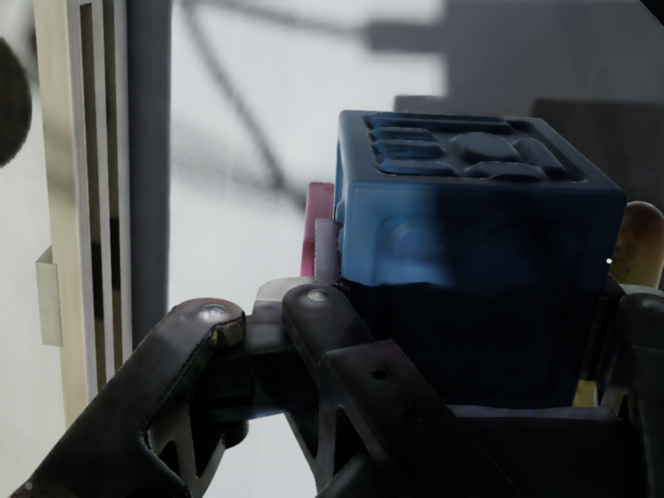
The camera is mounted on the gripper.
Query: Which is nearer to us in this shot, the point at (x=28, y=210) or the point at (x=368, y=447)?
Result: the point at (x=368, y=447)
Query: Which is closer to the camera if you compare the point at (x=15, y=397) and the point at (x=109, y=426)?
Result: the point at (x=109, y=426)
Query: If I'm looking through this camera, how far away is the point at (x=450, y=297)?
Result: 133 millimeters
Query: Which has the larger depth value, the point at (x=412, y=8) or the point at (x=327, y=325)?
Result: the point at (x=412, y=8)
